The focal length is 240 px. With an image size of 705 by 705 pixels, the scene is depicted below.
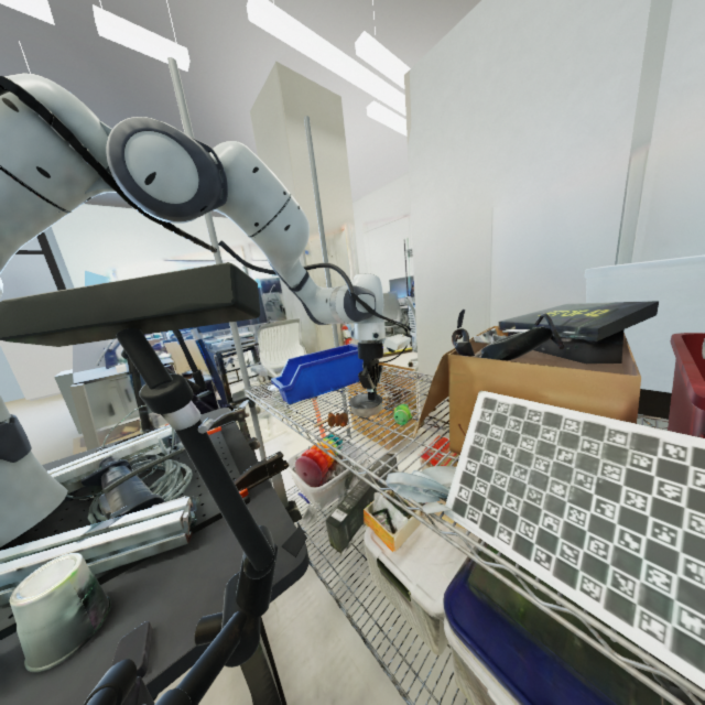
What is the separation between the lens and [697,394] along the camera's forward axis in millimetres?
243

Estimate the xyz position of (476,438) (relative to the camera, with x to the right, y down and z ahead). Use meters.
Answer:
(0.194, 0.136, 0.379)

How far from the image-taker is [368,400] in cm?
73.1

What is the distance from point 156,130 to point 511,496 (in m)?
0.61

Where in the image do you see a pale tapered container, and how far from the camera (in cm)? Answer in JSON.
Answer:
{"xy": [40, 604], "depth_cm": 21.5}

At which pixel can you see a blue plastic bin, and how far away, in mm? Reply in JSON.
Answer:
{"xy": [323, 365], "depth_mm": 846}

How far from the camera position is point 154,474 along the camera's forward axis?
1.515 ft

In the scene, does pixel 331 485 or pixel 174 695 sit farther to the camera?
pixel 331 485

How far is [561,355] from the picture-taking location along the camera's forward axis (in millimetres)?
474

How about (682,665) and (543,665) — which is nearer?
(682,665)

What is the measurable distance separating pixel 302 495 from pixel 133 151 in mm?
1281

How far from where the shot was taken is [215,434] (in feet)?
1.92

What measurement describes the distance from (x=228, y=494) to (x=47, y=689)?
0.790 feet

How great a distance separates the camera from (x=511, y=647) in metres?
0.49

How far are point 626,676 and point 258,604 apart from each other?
70.5cm

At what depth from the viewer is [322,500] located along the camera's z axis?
3.527 feet

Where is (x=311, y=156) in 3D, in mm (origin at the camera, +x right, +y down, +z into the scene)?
(-188, -891, 1099)

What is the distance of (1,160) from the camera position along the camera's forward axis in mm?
248

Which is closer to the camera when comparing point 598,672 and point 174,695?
point 174,695
